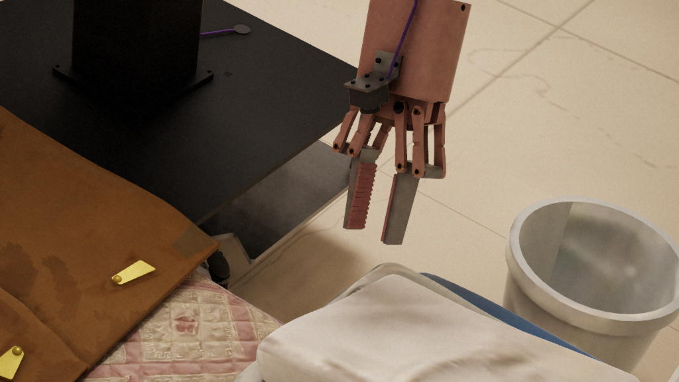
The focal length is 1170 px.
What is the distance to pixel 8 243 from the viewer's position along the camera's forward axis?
1.255m

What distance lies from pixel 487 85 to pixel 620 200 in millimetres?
423

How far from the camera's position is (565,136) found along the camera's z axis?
2.442 meters

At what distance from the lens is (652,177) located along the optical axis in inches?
93.55

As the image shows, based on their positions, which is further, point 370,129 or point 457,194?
point 457,194

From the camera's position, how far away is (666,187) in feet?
7.730

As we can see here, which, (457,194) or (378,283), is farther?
(457,194)

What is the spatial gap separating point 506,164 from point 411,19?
143.7 cm

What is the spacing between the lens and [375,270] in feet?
3.405

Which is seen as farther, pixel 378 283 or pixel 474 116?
pixel 474 116

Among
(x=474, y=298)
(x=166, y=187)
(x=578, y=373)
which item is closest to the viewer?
(x=578, y=373)

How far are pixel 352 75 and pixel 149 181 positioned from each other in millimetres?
436

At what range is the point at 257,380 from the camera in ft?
3.083

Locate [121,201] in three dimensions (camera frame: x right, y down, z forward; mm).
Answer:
(-245, 12, 1317)

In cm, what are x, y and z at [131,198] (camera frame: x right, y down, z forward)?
(-23.5, 0.9, 132.7)

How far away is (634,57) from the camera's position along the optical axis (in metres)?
2.759

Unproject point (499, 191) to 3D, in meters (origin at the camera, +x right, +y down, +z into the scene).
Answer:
(0.307, 0.001, 2.254)

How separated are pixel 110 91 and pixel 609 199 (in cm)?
105.4

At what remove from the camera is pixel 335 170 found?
194.8 centimetres

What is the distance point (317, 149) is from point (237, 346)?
0.816m

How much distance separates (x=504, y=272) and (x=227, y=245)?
1.604ft

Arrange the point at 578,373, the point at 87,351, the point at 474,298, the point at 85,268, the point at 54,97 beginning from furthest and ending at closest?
1. the point at 54,97
2. the point at 85,268
3. the point at 87,351
4. the point at 474,298
5. the point at 578,373

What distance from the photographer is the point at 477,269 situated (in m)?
2.061
